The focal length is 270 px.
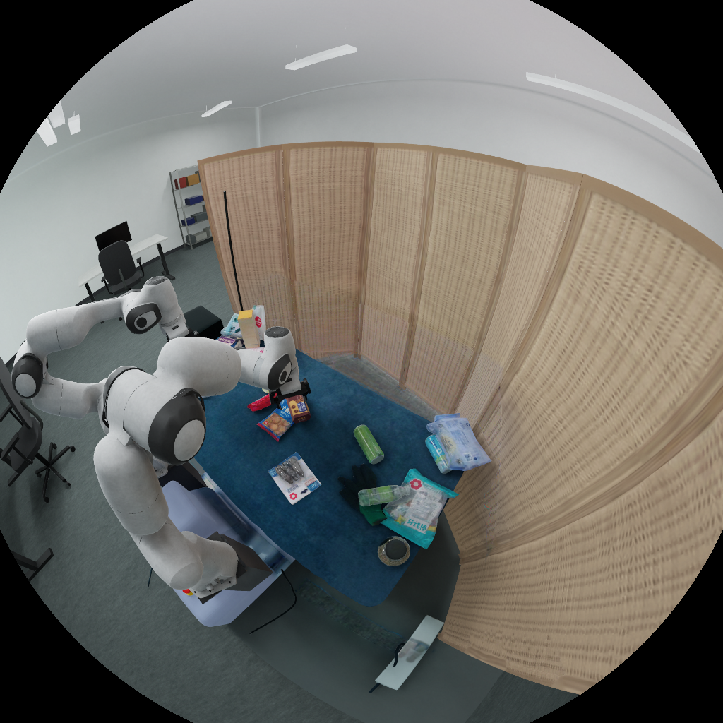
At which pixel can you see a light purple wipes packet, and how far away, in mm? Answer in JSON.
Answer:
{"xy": [452, 432], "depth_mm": 928}

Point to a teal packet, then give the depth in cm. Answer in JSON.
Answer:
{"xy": [416, 520], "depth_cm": 74.5}

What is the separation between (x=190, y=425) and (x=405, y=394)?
1918mm

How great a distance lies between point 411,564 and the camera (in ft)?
4.014

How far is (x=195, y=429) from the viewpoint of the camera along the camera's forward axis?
0.329m

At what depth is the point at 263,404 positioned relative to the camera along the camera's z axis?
1.057 m

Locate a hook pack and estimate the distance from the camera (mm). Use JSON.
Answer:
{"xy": [298, 485], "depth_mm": 850}

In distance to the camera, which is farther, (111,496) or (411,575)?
(411,575)

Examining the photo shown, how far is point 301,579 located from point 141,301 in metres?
1.488

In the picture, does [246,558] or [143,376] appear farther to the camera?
[246,558]

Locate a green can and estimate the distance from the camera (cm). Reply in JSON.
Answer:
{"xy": [363, 441], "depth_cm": 93.3}

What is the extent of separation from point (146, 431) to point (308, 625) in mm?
1439

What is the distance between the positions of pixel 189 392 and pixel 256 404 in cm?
73.3

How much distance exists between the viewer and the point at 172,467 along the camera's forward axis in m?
0.837

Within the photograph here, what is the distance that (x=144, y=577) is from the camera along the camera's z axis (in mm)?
935

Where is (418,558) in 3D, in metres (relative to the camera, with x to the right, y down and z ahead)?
(0.320, 1.110, 1.247)

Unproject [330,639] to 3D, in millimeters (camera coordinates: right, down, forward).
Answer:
(-162, 1430, 890)

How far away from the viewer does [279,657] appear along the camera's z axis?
2.537 feet

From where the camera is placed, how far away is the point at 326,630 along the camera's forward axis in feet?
3.051

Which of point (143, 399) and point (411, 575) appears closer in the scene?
point (143, 399)

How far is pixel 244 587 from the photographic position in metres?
0.717
